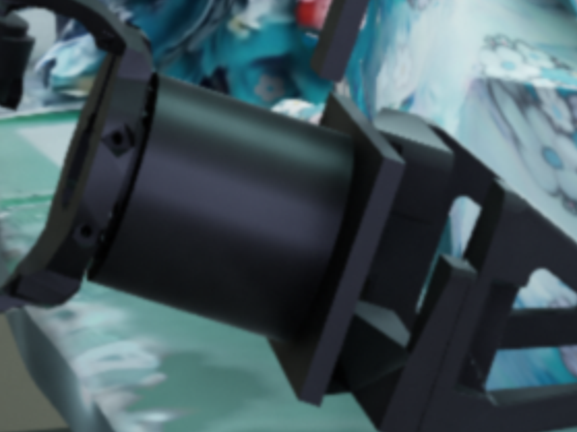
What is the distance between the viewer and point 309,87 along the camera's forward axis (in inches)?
70.16

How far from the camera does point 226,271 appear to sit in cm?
94.3

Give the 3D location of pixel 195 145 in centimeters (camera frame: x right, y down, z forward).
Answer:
(-2.4, -1.8, 93.9)

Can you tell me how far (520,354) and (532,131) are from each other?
0.270ft

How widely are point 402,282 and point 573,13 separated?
27.6 centimetres

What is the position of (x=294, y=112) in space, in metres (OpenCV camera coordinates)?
(0.003, -0.043, 1.531)

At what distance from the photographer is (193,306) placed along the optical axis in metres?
0.956

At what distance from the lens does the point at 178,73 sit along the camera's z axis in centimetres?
179.9

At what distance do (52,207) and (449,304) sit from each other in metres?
0.127

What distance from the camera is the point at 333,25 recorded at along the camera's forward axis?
95.6 cm

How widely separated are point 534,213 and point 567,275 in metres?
0.020

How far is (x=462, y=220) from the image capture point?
1.273m

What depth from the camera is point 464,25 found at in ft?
4.203

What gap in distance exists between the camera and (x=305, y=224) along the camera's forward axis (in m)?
0.942

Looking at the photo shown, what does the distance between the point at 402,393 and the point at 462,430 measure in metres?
0.019

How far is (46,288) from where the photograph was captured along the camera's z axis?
94.8 centimetres

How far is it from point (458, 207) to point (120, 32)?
34.0cm

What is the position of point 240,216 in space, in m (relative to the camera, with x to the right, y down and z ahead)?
(-0.012, 0.000, 0.939)
